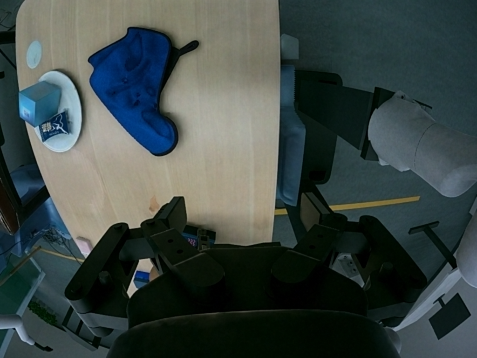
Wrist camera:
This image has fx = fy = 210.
Tell me the sideways distance I'd have to cover to line up with the spot at pixel x=130, y=97. Measure in inches.
Answer: 8.3 inches left
How far above or below the gripper's pointing line does the spot at pixel x=130, y=97 sit in the in-hand camera? Measure in inches.
Answer: 4.4 inches up
Along the hand's own axes, what displacement gets it to the spot at pixel x=255, y=114? Measure in inches.
Answer: 1.2 inches right, then 2.6 inches up, then 10.5 inches forward
Depth estimate for the spot at pixel x=146, y=21, please. Measure in inches.
Answer: 11.2 inches
